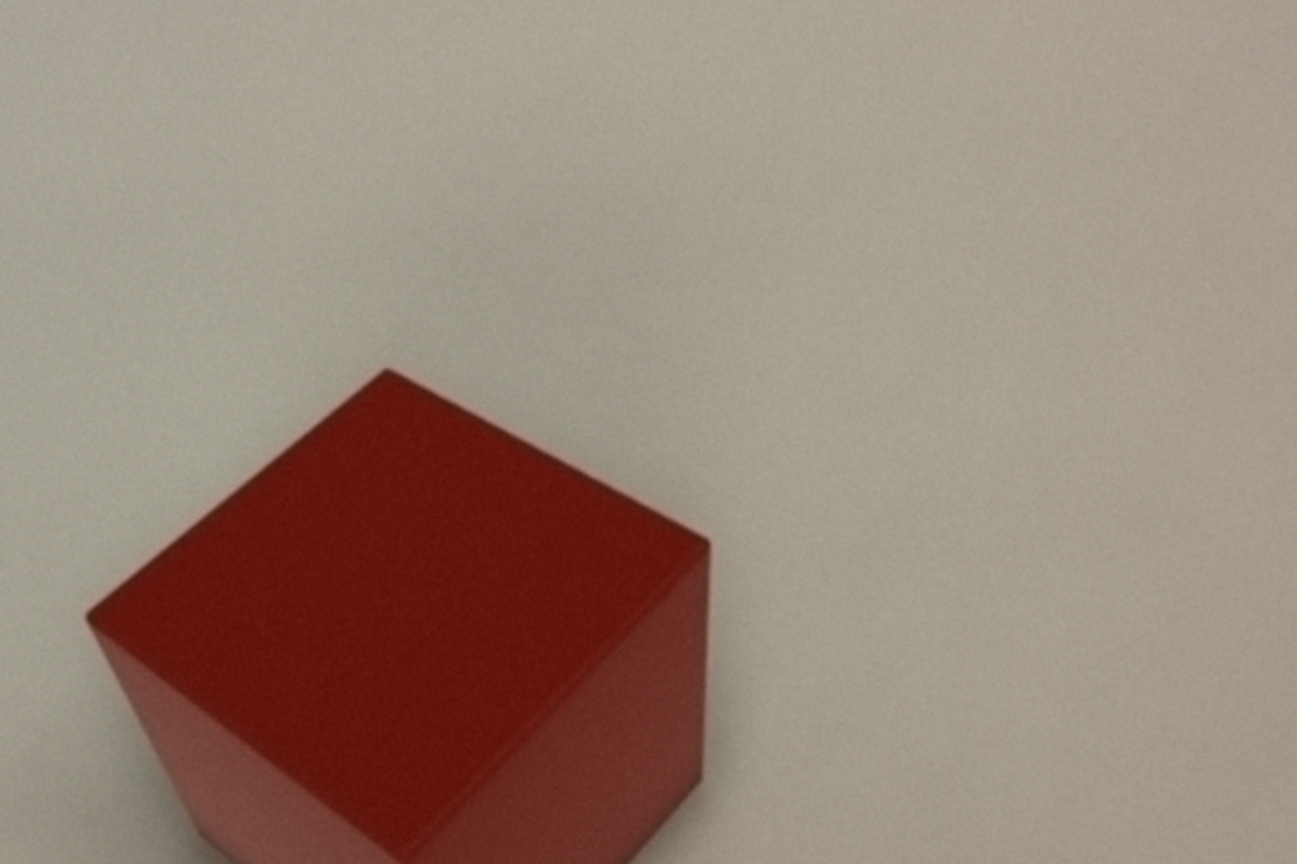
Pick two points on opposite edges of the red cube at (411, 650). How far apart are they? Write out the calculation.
Actual size ≈ 6.4 cm
Edge pixels: (231, 494), (641, 850)
Apparent size = √((641 - 231)² + (850 - 494)²) = 543 px
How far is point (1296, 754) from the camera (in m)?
0.174
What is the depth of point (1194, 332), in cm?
22.2
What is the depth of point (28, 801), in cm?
18.9
